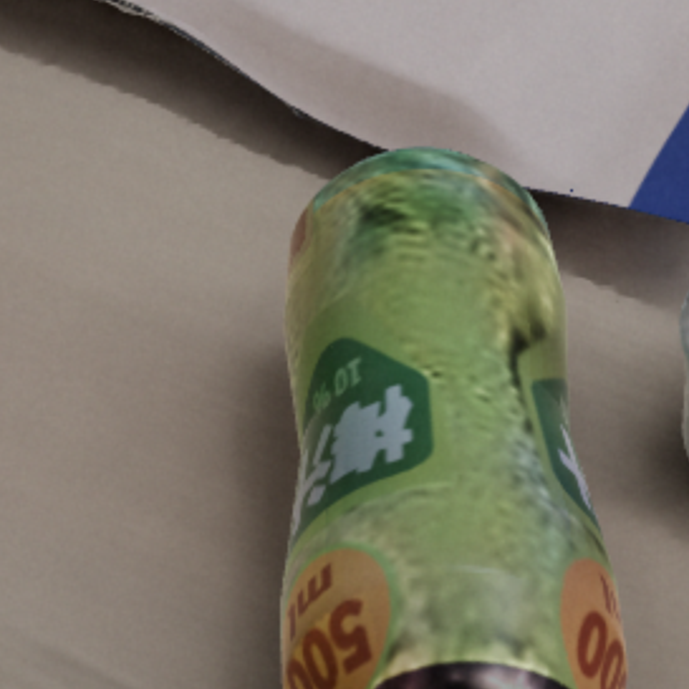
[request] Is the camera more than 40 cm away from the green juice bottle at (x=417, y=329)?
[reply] yes
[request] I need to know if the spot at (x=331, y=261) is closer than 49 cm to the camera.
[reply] no
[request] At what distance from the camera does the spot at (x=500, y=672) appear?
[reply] Somewhere near 55.4 cm.
